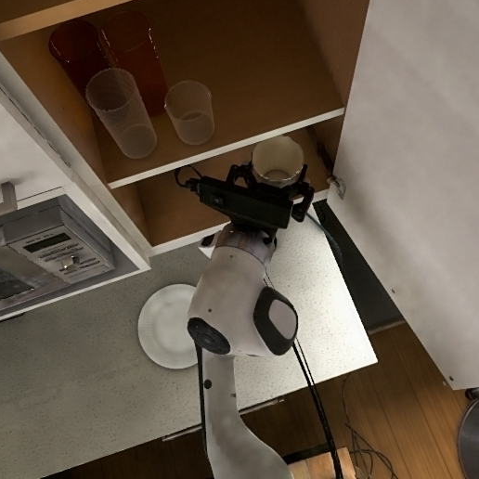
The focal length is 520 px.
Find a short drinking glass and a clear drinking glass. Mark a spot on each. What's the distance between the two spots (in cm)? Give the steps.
Short drinking glass: at (185, 101), depth ≈ 73.3 cm
Clear drinking glass: at (116, 97), depth ≈ 69.2 cm
Difference in the image plane ≈ 8.8 cm
Depth difference = 73.3 - 69.2 = 4.1 cm
Total distance = sqrt(difference in the image plane^2 + depth difference^2) = sqrt(8.8^2 + 4.1^2) = 9.7 cm
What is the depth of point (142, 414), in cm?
137.4
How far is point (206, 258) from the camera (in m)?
1.52
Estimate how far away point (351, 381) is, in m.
2.19
